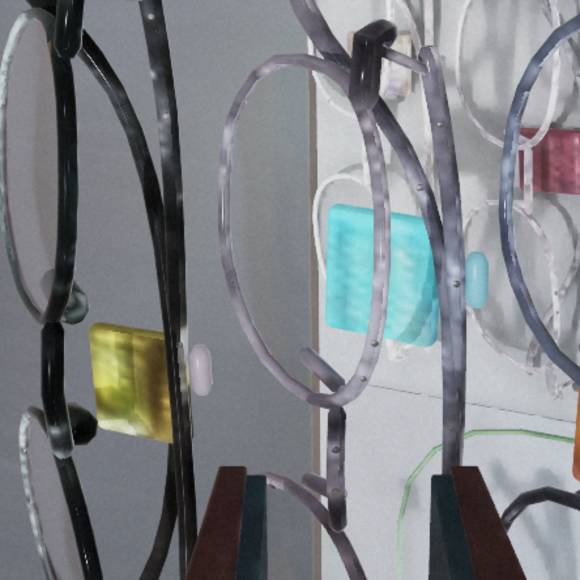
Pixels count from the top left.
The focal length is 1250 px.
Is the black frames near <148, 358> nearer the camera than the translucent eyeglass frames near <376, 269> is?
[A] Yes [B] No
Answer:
[B] No
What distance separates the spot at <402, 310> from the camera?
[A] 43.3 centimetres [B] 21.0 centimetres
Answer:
[B] 21.0 centimetres
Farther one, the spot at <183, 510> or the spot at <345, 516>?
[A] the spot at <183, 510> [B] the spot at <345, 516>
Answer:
[A] the spot at <183, 510>
